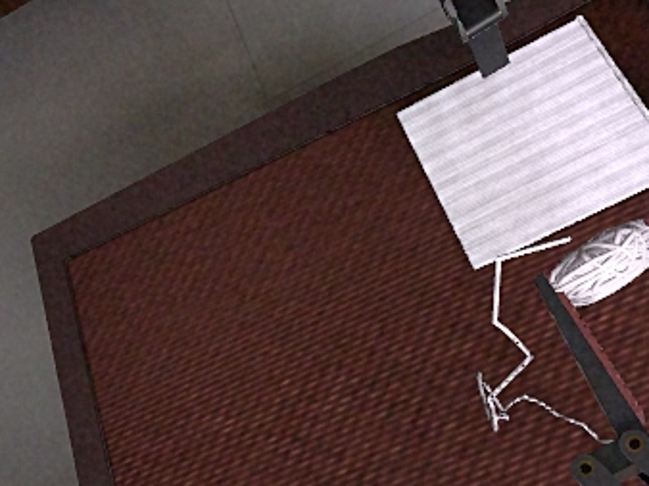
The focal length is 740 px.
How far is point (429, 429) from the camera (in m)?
0.55
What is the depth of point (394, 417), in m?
0.56
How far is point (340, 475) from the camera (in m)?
0.56
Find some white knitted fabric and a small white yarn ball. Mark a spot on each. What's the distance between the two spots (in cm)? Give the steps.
White knitted fabric: pixel (559, 133), depth ≈ 58.7 cm
Small white yarn ball: pixel (607, 273), depth ≈ 30.0 cm
Difference in the image plane ≈ 14.0 cm
Depth difference = 58.7 - 30.0 = 28.7 cm
Distance = sqrt(difference in the image plane^2 + depth difference^2) = sqrt(14.0^2 + 28.7^2) = 31.9 cm
